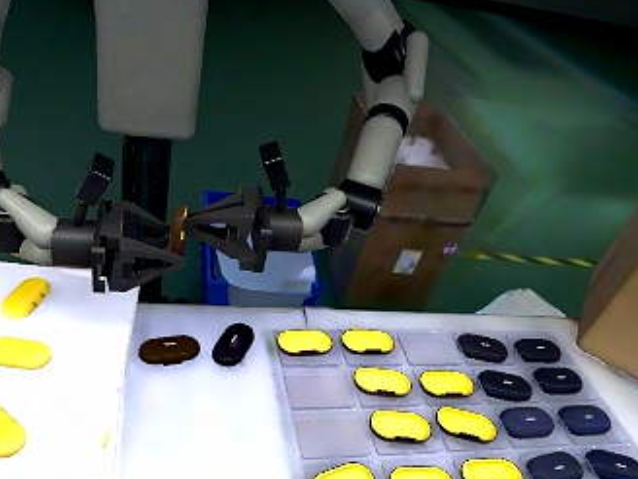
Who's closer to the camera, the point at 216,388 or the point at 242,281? The point at 216,388.
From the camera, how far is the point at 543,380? 847 mm.
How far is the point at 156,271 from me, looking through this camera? 602 mm.
